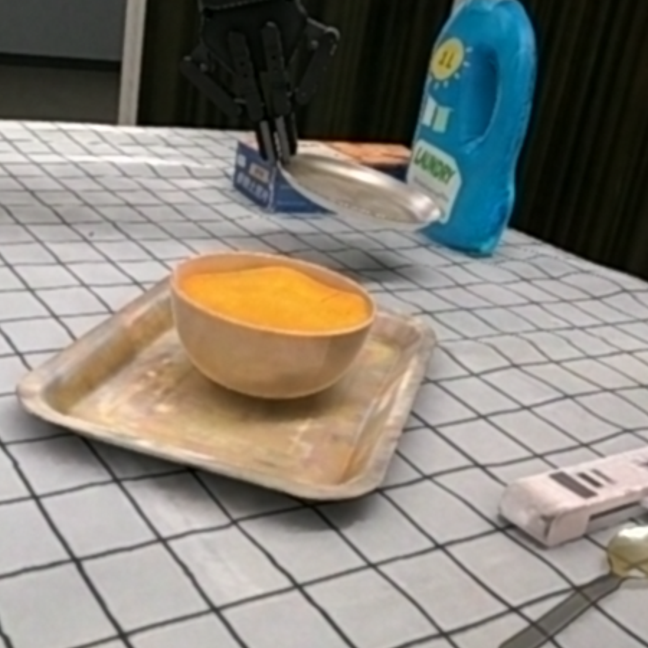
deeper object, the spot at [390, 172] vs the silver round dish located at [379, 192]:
the spot at [390, 172]
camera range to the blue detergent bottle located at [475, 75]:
845 millimeters
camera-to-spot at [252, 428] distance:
487 millimeters
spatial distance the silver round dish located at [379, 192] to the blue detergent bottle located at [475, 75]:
141 millimeters
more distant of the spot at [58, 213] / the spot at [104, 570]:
the spot at [58, 213]
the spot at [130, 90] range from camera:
1471 millimeters
